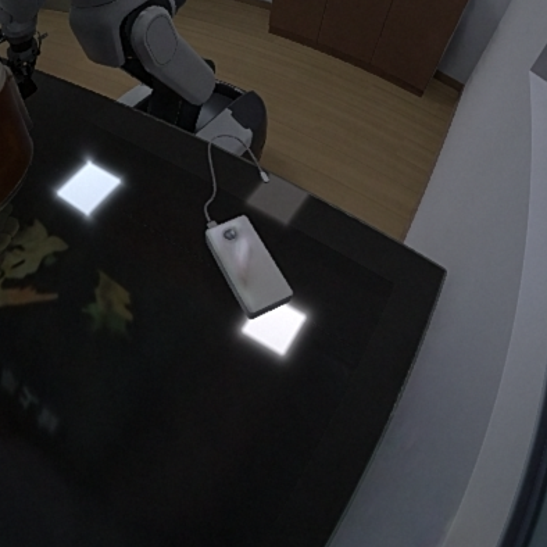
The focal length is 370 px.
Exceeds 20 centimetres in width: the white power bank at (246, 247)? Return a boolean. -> false
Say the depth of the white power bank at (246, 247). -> about 53.2 centimetres
